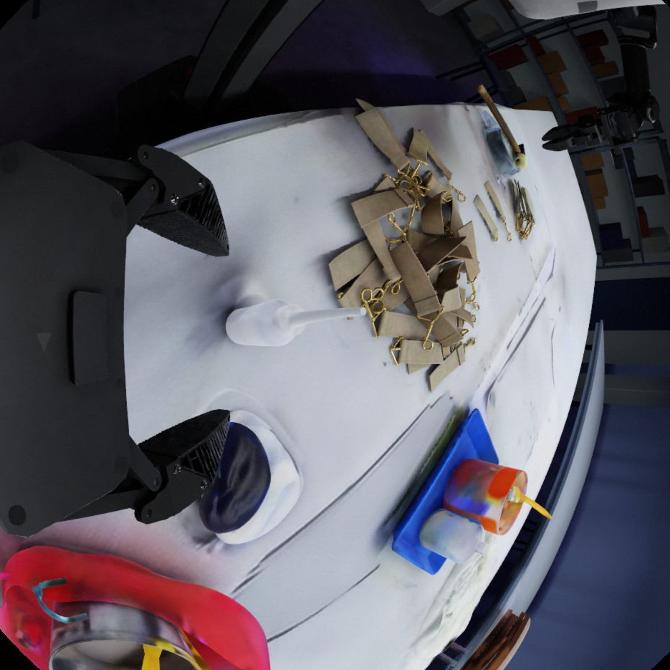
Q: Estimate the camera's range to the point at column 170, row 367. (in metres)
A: 0.261 meters.
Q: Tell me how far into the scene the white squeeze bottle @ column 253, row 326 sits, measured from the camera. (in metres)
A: 0.227 meters.
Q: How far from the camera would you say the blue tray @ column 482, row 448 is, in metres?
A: 0.584 meters.
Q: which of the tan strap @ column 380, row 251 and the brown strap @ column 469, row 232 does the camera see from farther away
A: The brown strap.
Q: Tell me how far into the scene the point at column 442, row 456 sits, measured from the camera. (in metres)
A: 0.507 meters.
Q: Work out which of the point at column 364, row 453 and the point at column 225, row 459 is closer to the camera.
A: The point at column 225, row 459.
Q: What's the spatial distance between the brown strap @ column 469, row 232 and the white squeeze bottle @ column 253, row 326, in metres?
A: 0.383 meters.
